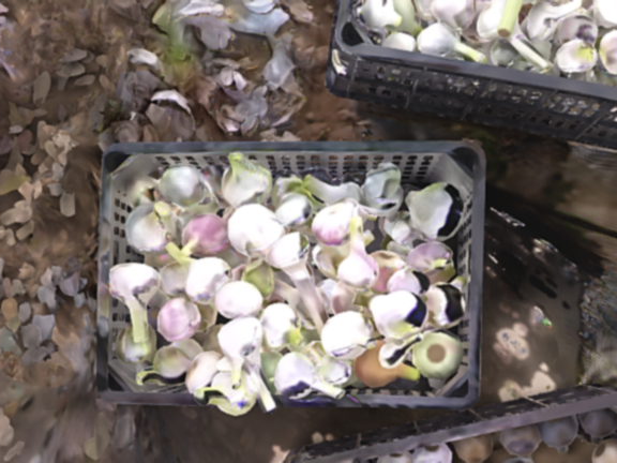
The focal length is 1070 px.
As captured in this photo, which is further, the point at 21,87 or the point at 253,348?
the point at 21,87

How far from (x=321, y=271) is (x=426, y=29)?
0.299 metres

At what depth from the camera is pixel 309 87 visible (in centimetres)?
143.4

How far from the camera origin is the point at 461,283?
4.093 ft

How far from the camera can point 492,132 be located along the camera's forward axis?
1.426 meters

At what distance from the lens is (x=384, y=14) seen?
46.25 inches

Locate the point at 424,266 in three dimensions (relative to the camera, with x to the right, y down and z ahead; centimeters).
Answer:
(13.1, 3.9, 121.9)

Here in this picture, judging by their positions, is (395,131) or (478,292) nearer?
(478,292)

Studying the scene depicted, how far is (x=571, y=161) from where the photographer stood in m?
1.422

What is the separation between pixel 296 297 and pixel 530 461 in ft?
1.053

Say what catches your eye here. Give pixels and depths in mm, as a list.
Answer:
- bulb (286, 320): 1175 mm
- black plastic crate (605, 132): 1405 mm

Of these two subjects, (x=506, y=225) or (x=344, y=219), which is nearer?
(x=344, y=219)

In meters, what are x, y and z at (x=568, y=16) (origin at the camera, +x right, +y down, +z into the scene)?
(0.294, -0.244, 1.227)

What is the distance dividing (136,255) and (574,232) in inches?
22.46

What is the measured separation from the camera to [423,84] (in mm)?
1374

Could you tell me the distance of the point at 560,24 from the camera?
1.210m

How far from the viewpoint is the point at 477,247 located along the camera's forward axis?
3.874ft

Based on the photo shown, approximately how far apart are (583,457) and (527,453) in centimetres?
8.4
